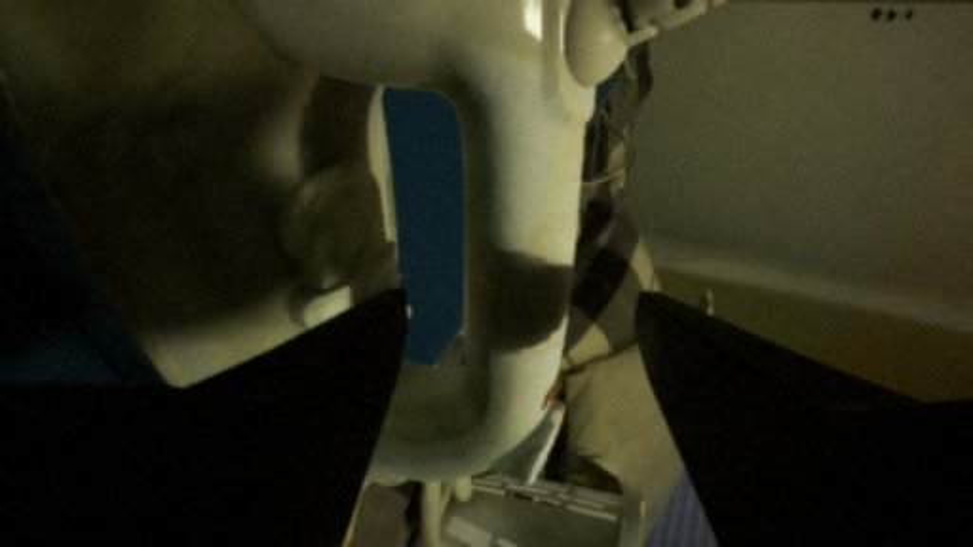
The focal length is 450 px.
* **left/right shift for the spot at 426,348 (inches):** left 2
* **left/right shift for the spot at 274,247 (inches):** left 3
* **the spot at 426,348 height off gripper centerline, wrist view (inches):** down 5
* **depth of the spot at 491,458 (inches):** 6
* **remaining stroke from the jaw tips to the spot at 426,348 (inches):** 7
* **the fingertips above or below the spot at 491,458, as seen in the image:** above
